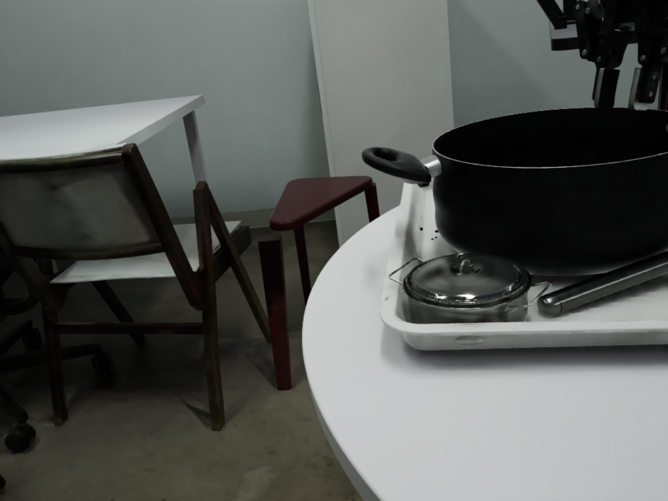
Say how far the desk chair located at 30,359 is from the spot at 389,446.
[A] 171 cm
[B] 262 cm
[C] 616 cm
[D] 402 cm
-> A
From the camera, how far is the red stool located at 297,211?
[A] 60 cm
[B] 169 cm
[C] 101 cm
[D] 283 cm
-> B
Not the pixel distance, the real one: how far is the metal cookware located at 475,283 from the red stool located at 297,211?
[A] 67 cm
[B] 126 cm
[C] 36 cm
-> B
Depth to the desk chair located at 30,359, please.
[A] 181 cm
[B] 87 cm
[C] 125 cm
[D] 261 cm
-> A
How far from the camera would you say the metal cookware located at 475,283 is?
[A] 86 cm
[B] 46 cm
[C] 163 cm
[D] 308 cm
-> B
What's the distance from my viewpoint to the spot at 154,440?
[A] 156 cm
[B] 241 cm
-> A
